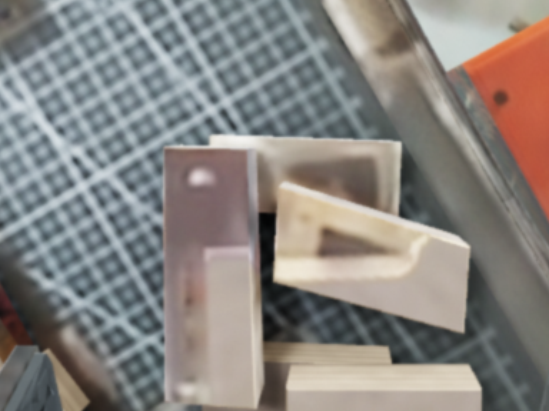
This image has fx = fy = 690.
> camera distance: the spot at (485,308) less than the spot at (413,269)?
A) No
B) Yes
A
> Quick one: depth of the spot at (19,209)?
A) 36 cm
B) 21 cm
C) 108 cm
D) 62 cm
B
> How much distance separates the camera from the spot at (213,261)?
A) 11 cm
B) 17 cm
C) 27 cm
B
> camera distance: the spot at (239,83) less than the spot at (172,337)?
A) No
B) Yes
A
